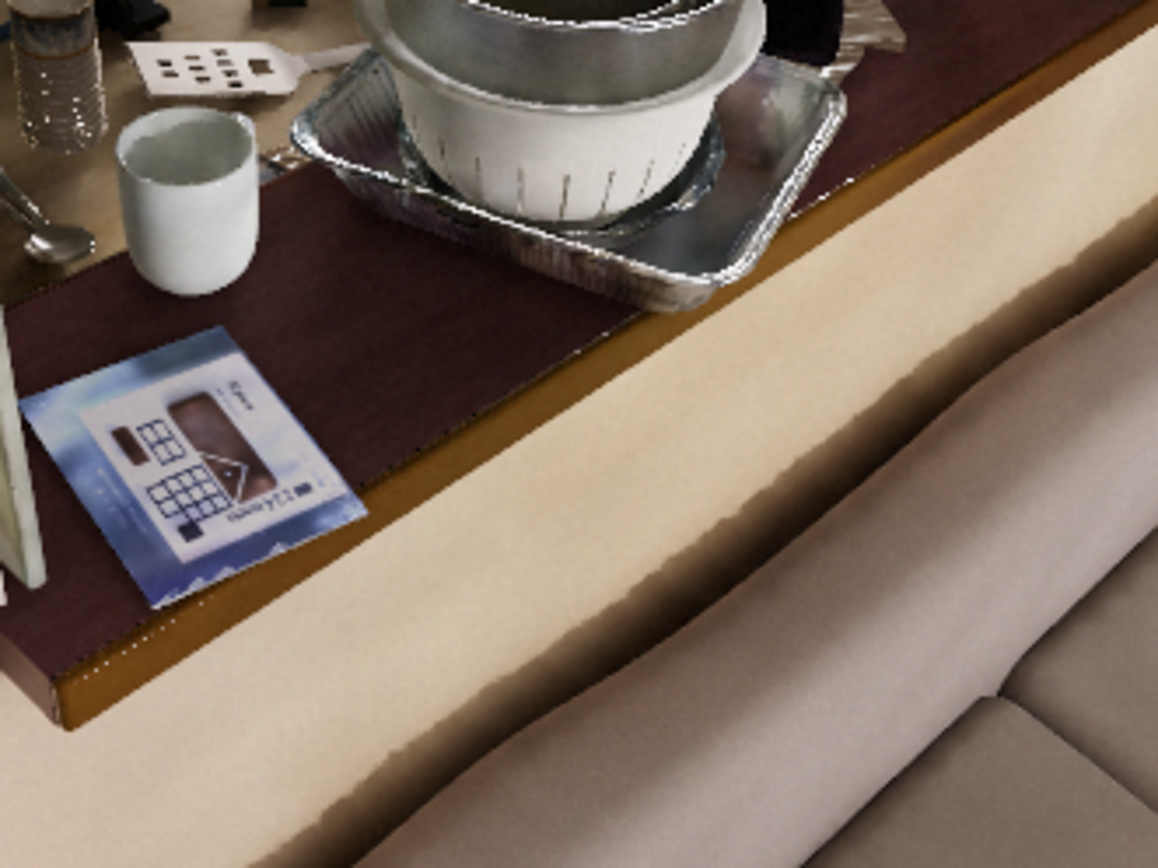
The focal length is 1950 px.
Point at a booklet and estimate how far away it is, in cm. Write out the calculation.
Location: (183, 411)
Endpoints: (94, 523), (279, 398)
Apparent size = sqrt((279 - 94)^2 + (523 - 398)^2) = 223 px
Actual size: about 13.3 cm
Distance from the camera = focal length * actual size / apparent size = 1950 * 13.3 / 223 = 116.3 cm
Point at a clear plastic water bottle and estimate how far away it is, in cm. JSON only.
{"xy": [61, 57], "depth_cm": 149.8}
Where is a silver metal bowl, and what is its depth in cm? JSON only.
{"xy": [540, 57], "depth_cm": 116.0}
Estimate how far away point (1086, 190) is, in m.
2.017
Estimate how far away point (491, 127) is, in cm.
120.9
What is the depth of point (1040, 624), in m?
1.929
